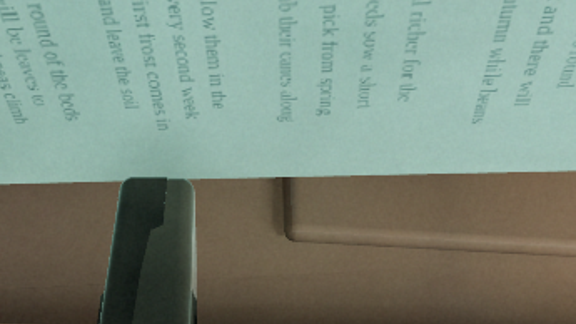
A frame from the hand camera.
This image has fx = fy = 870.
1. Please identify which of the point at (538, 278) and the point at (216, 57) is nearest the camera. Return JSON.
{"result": "point at (216, 57)"}
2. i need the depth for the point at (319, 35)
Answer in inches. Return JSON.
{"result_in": 5.0}
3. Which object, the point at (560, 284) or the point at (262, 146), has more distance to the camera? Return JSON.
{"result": "point at (560, 284)"}
